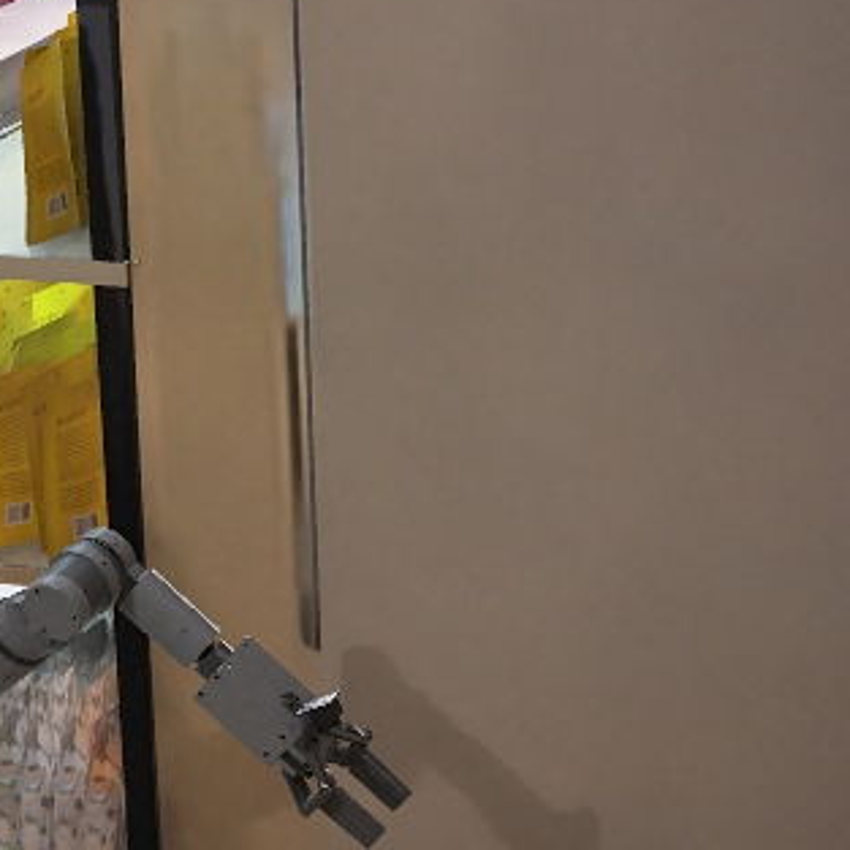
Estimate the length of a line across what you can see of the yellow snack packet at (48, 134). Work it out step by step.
Physical span ≈ 18.6 cm
Endpoints: (45, 52), (52, 238)
Apparent span = √((52 - 45)² + (238 - 52)²) = 186 px
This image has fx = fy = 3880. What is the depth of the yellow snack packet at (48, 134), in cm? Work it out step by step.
Distance = focal length · physical span / apparent span = 3880 · 18.6 / 186 = 388.0 cm
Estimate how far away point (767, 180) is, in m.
3.52
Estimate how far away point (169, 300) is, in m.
3.79
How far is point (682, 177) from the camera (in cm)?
355.4
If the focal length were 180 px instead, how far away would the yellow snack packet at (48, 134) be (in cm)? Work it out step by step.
Distance = focal length · physical span / apparent span = 180 · 18.6 / 186 = 18.0 cm
